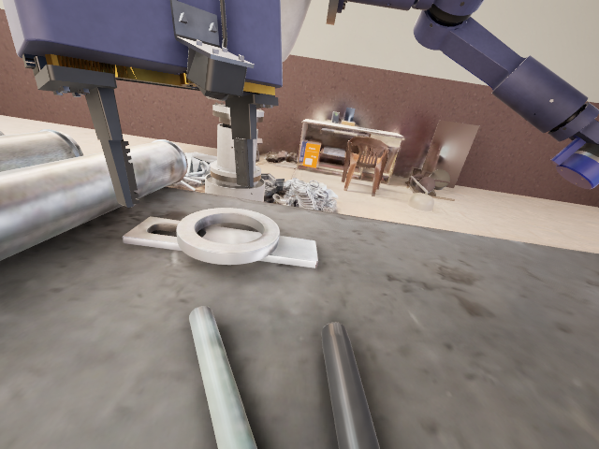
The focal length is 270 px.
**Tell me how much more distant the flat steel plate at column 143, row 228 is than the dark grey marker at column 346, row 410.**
Something like 12.5 centimeters.

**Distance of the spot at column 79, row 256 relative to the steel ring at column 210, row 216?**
Around 10.2 centimeters, point to point.

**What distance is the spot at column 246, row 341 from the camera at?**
Roughly 15.7 centimeters from the viewpoint.

